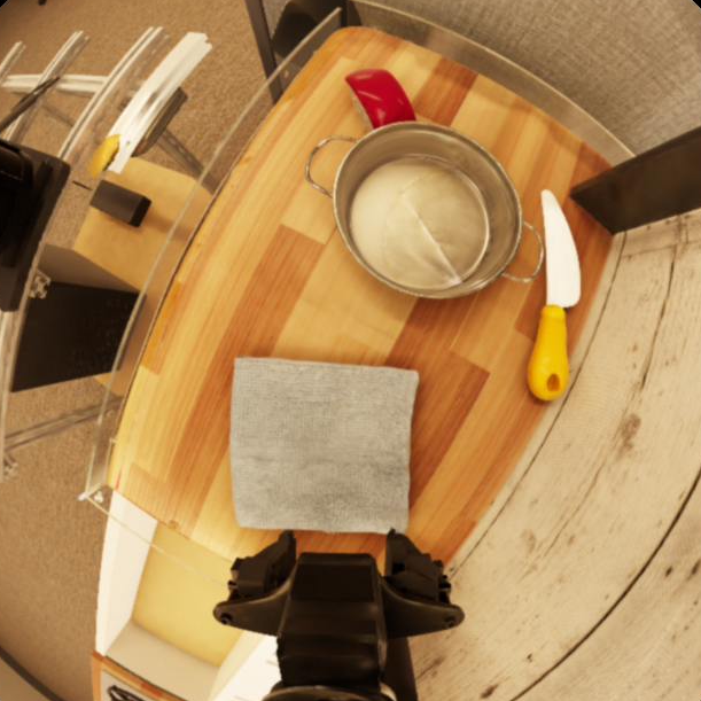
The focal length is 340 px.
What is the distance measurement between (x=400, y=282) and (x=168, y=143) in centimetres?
36.1

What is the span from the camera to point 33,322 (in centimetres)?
29.2

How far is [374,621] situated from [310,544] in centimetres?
14.4

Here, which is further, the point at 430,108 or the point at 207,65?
the point at 207,65

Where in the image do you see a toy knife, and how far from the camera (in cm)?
[559, 288], 17.7 cm

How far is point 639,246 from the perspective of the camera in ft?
0.489

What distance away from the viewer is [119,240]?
1.749ft

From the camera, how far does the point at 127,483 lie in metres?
0.195

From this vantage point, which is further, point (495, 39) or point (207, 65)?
point (207, 65)

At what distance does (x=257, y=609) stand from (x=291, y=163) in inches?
8.89

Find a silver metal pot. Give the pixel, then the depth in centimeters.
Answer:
(452,210), 18.1 centimeters

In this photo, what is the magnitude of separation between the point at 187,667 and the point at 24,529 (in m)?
1.223

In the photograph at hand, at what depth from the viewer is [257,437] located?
175 millimetres

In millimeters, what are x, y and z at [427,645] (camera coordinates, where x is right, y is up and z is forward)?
(50, -189, 156)

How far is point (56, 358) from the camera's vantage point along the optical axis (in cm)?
35.8

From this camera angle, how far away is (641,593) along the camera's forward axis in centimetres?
6.6

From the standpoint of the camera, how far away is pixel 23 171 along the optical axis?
0.463ft

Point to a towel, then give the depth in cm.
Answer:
[356,462], 18.4 cm

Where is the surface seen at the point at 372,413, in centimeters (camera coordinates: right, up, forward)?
(1.2, -3.4, 18.1)

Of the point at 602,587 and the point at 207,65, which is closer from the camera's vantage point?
the point at 602,587
